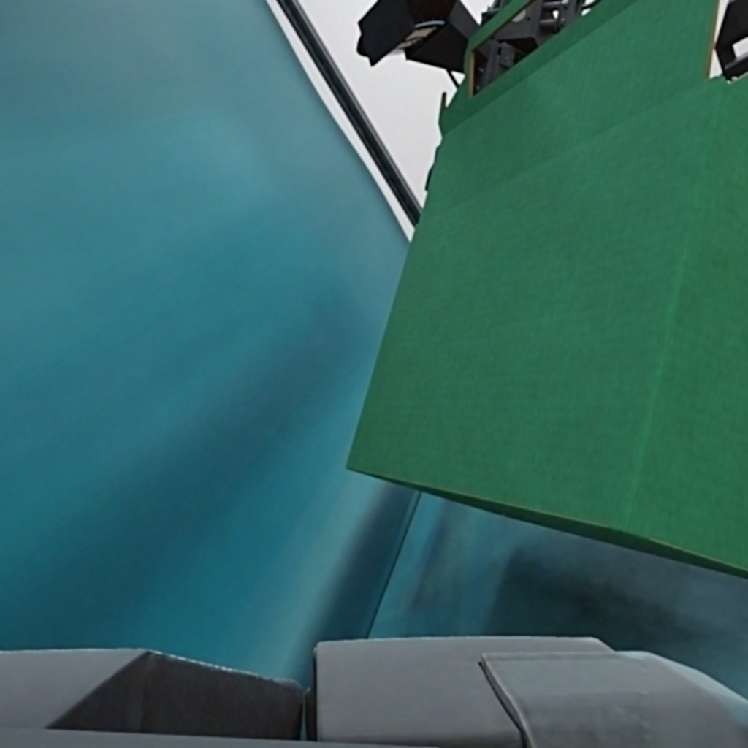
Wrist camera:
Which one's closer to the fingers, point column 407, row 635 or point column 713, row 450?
point column 713, row 450
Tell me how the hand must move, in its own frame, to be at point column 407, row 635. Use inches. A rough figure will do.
right by 1 inch, down by 3 inches, forward by 13 inches
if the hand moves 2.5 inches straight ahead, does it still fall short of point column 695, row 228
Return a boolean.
true
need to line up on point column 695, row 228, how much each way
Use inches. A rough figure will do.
right by 5 inches, up by 5 inches
